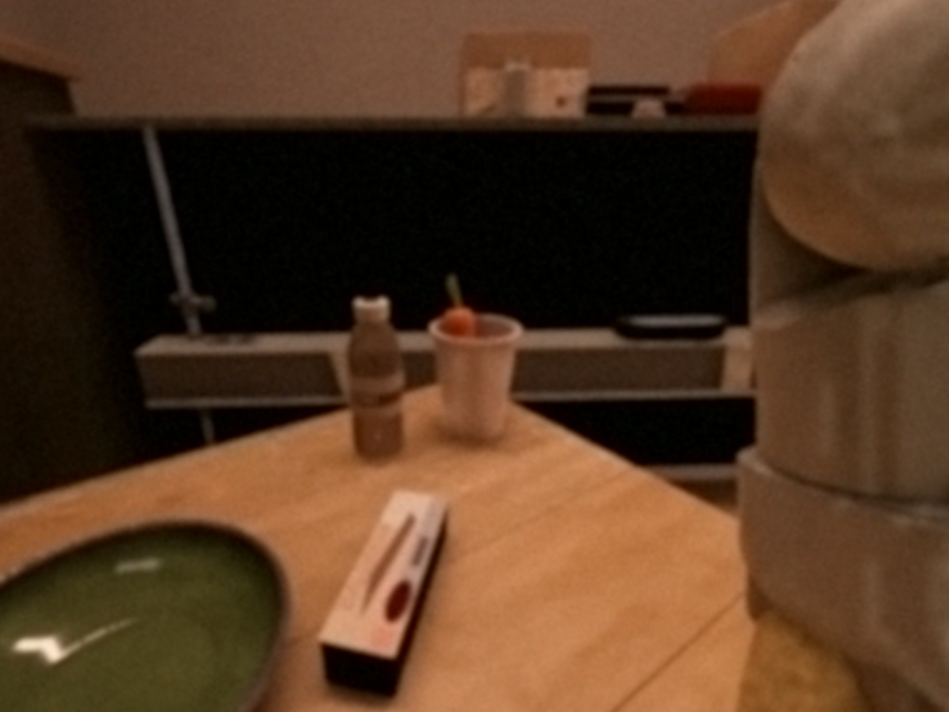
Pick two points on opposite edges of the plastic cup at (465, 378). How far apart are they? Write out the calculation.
Physical span ≈ 8.1 cm
Endpoints: (438, 378), (509, 378)
Span in the image = 509 - 438 = 71 px
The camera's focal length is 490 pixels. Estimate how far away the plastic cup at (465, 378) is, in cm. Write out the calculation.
Depth = focal length × physical span / span in the image = 490 × 8.1 / 71 = 55.9 cm
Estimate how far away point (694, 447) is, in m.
1.25
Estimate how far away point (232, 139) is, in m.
0.93
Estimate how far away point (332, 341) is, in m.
1.01
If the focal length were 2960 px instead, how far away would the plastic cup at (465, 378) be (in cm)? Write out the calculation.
Depth = focal length × physical span / span in the image = 2960 × 8.1 / 71 = 337.7 cm
